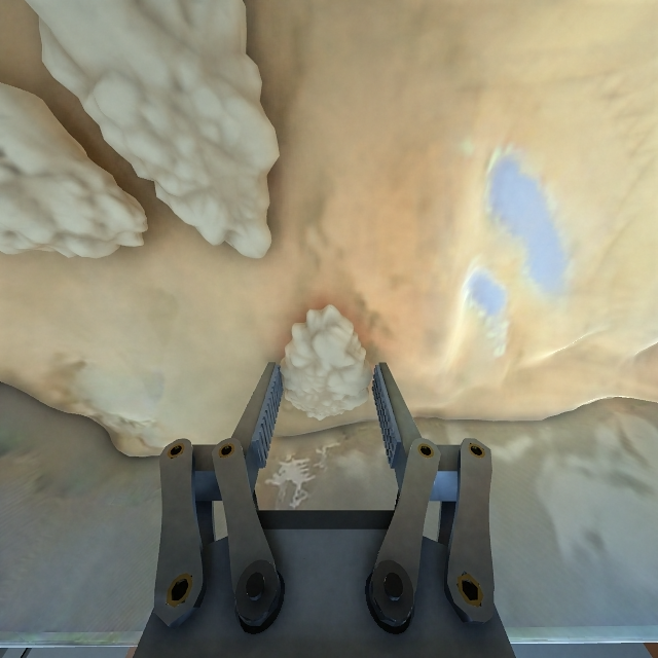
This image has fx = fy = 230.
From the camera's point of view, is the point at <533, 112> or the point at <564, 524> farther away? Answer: The point at <564, 524>.
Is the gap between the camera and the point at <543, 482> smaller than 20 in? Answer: Yep.
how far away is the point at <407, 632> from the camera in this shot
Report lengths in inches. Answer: 2.2 in.
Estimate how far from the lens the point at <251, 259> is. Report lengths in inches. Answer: 5.0 in.
